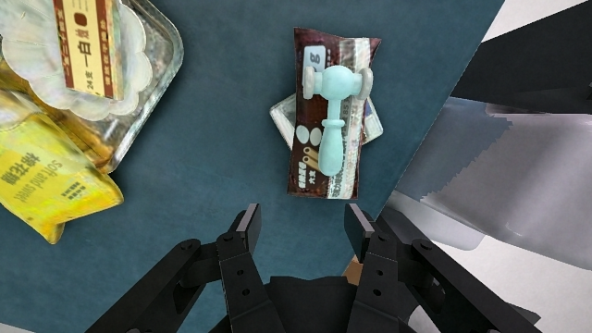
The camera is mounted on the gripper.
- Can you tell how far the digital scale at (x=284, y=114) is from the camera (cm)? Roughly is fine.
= 25
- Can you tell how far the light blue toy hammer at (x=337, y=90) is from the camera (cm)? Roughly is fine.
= 20
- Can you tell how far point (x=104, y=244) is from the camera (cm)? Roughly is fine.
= 33
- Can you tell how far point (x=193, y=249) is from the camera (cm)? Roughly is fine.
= 9
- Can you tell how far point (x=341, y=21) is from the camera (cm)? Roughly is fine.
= 23
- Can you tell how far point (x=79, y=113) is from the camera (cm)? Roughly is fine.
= 24
